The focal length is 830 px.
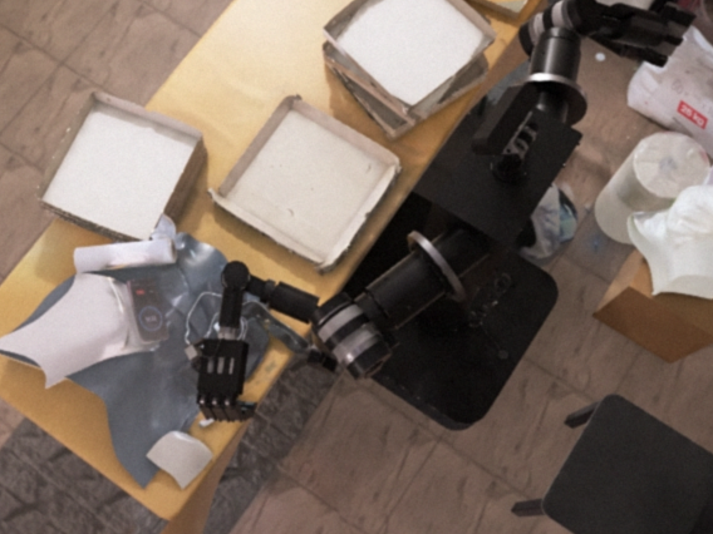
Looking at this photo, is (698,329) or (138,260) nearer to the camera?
(138,260)

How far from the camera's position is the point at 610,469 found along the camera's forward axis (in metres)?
2.433

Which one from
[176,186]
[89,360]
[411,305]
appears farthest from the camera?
[176,186]

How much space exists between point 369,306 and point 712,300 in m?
1.506

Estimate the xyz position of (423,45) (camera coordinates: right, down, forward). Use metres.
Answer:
(0.182, -0.611, 2.315)

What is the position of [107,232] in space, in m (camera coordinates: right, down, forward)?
(-0.687, -0.095, 2.241)

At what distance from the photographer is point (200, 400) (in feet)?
6.080

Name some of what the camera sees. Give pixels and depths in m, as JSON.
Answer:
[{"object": "black chair", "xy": [649, 476], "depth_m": 2.431}, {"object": "black bag", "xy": [257, 337], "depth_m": 2.156}, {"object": "stacked tray", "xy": [132, 144], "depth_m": 2.240}]

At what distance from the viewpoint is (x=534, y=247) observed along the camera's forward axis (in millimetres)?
2753

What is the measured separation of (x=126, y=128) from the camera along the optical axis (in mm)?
2255

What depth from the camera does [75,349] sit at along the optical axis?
6.514 feet

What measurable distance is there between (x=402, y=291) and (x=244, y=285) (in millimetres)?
494

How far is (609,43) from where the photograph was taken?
2.096 meters

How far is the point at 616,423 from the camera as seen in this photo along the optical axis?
247.4 cm

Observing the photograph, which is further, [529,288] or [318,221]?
[529,288]

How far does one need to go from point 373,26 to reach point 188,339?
100.4 cm

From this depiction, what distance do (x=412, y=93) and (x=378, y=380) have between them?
958 millimetres

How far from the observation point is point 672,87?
3.162 metres
